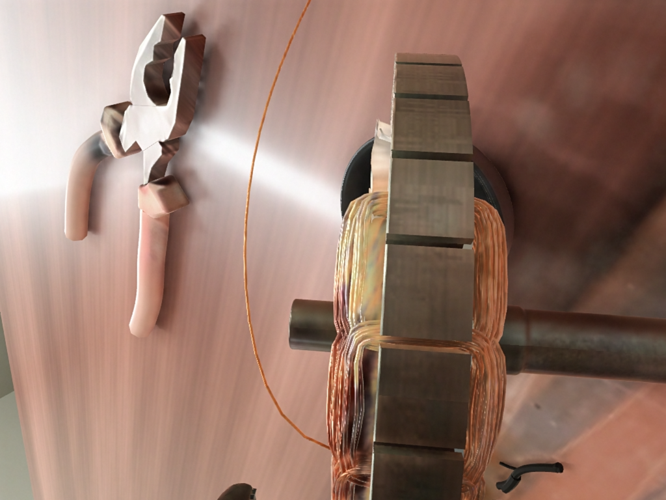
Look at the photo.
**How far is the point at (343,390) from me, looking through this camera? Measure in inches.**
Close to 3.7 in.

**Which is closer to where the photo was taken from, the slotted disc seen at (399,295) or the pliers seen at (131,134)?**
The slotted disc sits closer.

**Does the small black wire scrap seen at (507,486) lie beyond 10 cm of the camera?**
Yes

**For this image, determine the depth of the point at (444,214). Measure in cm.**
8.3 cm from the camera.

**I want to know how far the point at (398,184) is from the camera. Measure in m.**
Close to 0.085 m.

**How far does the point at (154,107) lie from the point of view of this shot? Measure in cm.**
Approximately 25.7 cm.

